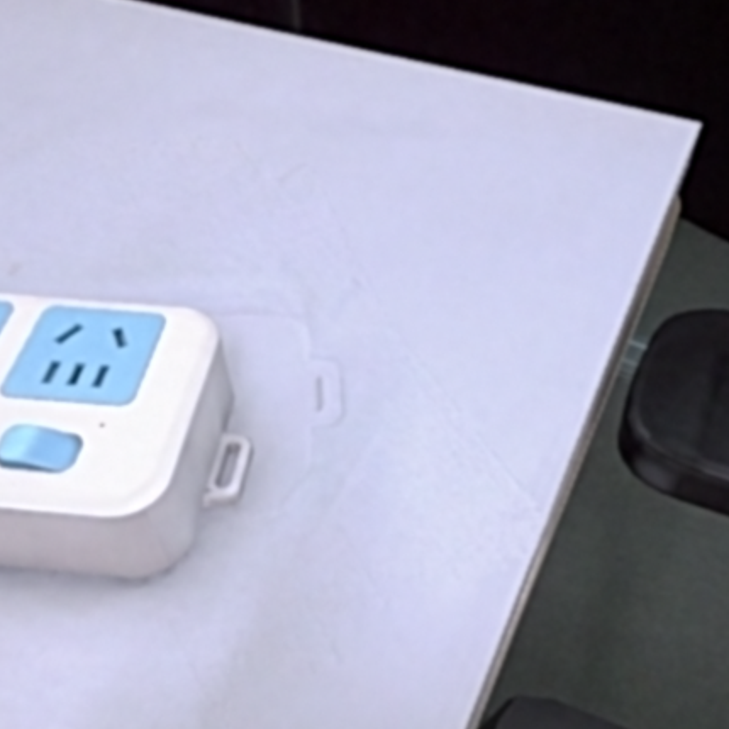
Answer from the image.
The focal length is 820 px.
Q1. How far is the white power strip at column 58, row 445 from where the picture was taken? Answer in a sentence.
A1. From the viewpoint of this photo, the white power strip at column 58, row 445 is 19.0 cm away.

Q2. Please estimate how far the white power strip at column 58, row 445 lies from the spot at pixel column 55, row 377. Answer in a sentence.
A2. The distance separating the white power strip at column 58, row 445 and the spot at pixel column 55, row 377 is roughly 2.4 cm.

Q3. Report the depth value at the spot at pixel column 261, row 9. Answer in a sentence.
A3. Looking through the camera, the spot at pixel column 261, row 9 is about 126.9 cm away.

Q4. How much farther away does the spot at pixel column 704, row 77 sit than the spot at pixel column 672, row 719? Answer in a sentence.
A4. From the camera, the spot at pixel column 704, row 77 is more distant than the spot at pixel column 672, row 719 by 47.2 cm.

